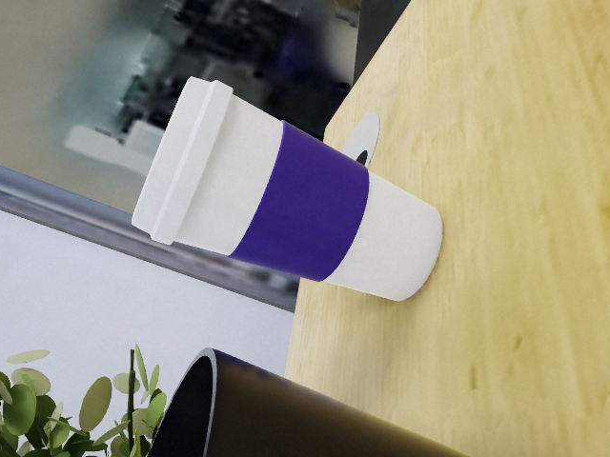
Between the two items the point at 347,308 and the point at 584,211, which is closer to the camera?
the point at 584,211

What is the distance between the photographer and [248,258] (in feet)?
1.030

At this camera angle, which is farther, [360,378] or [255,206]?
[360,378]

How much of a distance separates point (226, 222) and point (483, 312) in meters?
0.135

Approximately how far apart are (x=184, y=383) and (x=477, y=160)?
0.235 meters

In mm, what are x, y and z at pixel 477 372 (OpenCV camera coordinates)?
(78, 66, 256)

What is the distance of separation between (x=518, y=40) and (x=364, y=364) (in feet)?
0.725

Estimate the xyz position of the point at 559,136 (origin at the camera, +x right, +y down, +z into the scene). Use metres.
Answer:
(0.119, -0.043, 0.264)

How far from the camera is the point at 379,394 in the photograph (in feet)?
1.090

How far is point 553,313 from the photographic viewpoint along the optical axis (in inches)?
8.85

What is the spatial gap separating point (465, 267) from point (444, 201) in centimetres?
6.2

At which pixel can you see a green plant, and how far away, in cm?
[22, 415], 17.8 cm

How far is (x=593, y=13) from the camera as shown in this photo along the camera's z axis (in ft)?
0.900

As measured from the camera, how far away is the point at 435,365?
0.290 metres

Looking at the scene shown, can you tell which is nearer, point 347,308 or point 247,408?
point 247,408

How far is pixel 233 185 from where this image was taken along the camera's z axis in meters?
0.284

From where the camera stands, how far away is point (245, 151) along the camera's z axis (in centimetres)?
28.6

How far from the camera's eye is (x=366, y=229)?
0.310 meters

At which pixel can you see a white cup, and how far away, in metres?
[329,236], 0.303 metres
